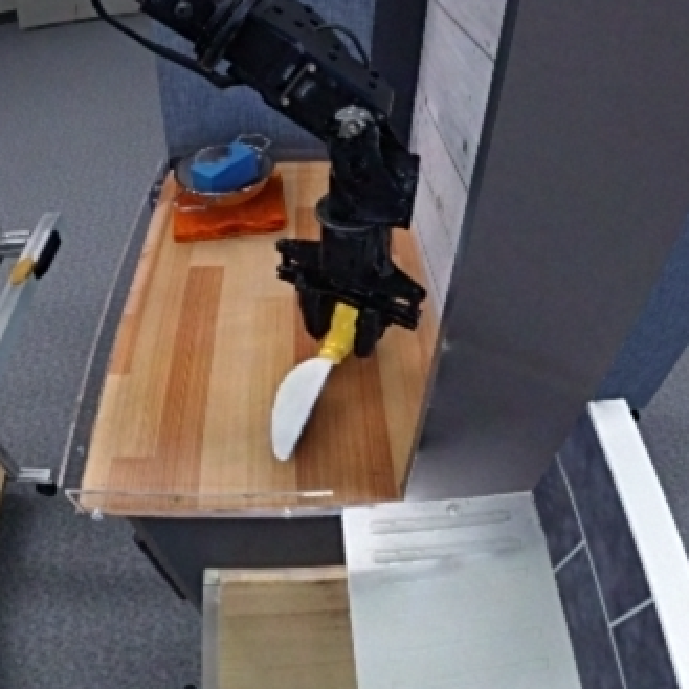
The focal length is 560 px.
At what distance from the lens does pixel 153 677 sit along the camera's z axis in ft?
2.417

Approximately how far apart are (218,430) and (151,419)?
48 mm

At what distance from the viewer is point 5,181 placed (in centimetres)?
165.8

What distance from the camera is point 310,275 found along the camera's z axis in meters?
0.342

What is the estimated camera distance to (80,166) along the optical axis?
5.610ft

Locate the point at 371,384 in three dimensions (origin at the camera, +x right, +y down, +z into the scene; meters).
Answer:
(0.019, 0.028, 0.387)

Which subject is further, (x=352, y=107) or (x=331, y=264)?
(x=331, y=264)

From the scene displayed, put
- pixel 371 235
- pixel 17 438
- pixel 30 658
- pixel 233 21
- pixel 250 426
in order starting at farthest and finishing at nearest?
pixel 17 438 > pixel 30 658 > pixel 250 426 > pixel 371 235 > pixel 233 21

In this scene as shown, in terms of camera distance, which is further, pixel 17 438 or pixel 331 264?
pixel 17 438

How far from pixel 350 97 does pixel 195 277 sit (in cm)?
25.9

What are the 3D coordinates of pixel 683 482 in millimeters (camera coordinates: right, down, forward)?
(697, 294, 986)

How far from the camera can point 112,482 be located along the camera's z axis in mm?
326

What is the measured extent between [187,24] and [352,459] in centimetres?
26.3

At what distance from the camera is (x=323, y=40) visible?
9.27 inches

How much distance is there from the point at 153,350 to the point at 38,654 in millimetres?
711

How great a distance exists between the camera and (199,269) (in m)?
0.461

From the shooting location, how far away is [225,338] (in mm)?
410
